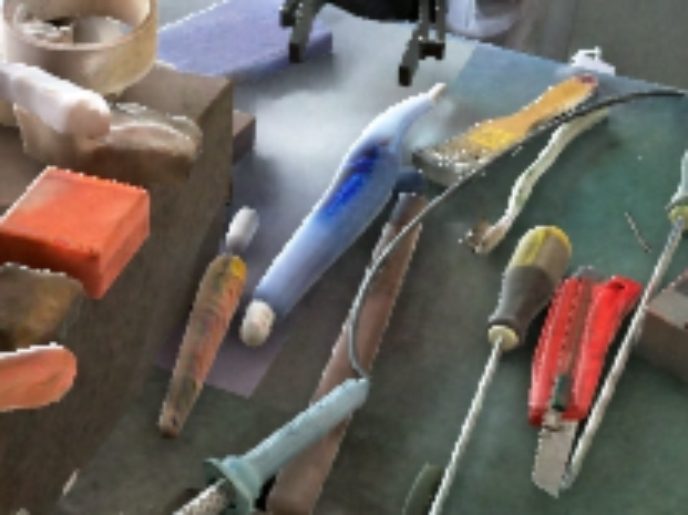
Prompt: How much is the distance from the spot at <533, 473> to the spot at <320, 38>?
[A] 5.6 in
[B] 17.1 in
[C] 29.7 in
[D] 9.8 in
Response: B

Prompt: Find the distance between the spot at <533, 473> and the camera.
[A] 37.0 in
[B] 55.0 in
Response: A

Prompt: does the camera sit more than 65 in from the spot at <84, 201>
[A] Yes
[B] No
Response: B

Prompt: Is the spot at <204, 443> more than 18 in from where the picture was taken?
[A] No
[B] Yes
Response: B

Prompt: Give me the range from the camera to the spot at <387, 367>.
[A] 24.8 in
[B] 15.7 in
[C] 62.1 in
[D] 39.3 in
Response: D

